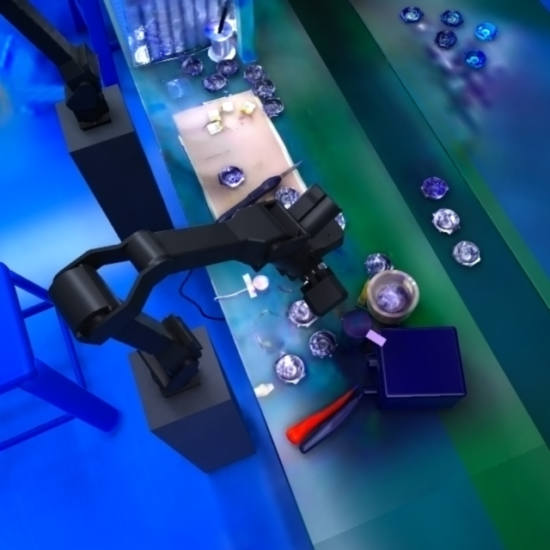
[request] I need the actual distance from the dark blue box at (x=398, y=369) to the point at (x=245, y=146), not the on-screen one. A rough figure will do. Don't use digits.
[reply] fifty-six centimetres
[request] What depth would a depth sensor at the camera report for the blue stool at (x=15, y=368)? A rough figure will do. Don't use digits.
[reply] one hundred sixteen centimetres
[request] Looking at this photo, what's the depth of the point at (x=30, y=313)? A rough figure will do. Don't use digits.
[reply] one hundred fifty-four centimetres
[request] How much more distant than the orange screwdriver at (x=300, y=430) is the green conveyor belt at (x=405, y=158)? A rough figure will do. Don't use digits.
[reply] twenty-four centimetres
